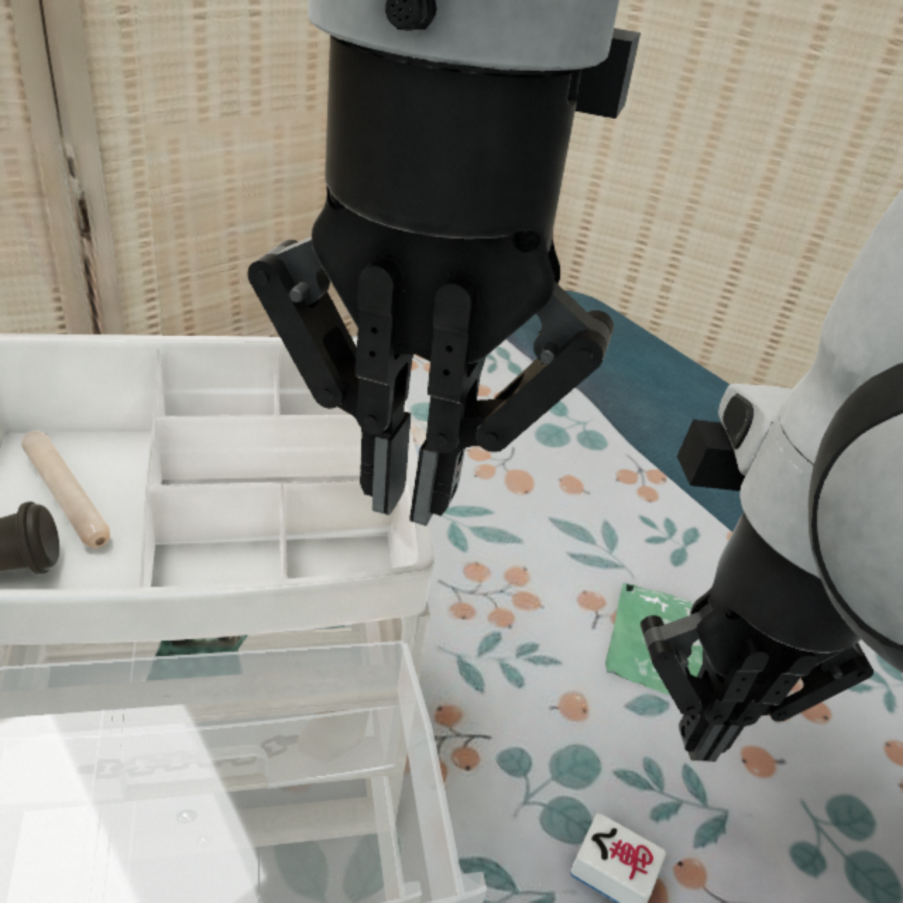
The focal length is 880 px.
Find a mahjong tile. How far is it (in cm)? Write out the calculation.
Position in the image: (624, 859)
Endpoints: (582, 845), (655, 882)
Size in pixels = √((655 − 582)² + (882 − 845)²) = 82 px
Physical size ≈ 4.3 cm
Depth = focal length × physical size ÷ size in pixels = 880 × 4.3 ÷ 82 = 46.1 cm
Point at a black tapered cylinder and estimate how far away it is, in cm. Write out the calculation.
Position in the image: (23, 538)
Endpoints: (29, 501), (29, 568)
Size in pixels = 568 − 501 = 67 px
Physical size ≈ 2.8 cm
Depth = focal length × physical size ÷ size in pixels = 880 × 2.8 ÷ 67 = 36.8 cm
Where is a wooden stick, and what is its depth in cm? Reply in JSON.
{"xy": [83, 512], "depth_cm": 39.0}
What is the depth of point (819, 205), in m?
1.02
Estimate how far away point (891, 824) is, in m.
0.55
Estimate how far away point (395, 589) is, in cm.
37.6
